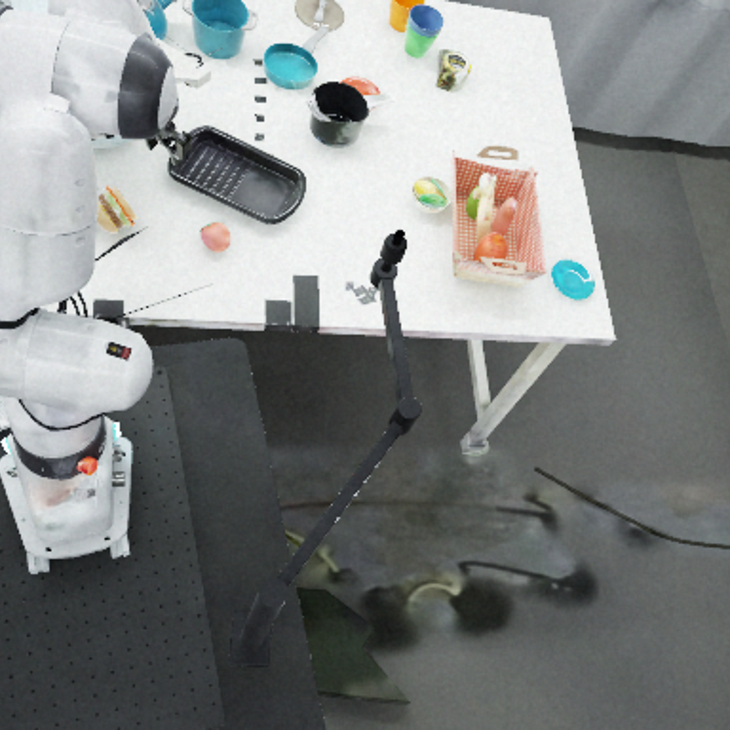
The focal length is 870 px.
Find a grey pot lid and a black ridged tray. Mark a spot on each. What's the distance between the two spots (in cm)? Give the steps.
Grey pot lid: at (322, 12), depth ~ 194.7 cm
Black ridged tray: at (223, 179), depth ~ 169.4 cm
Offset across the image ~ 45.3 cm
Depth offset = 194.7 - 169.4 = 25.3 cm
Straight-line distance = sqrt(offset across the image**2 + depth offset**2) = sqrt(45.3**2 + 25.3**2) = 51.9 cm
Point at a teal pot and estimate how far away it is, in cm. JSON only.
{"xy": [223, 25], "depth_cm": 186.8}
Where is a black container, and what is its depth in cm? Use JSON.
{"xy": [341, 116], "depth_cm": 184.8}
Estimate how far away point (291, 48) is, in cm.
187.7
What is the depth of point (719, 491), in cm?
263.1
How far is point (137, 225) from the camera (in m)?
1.600
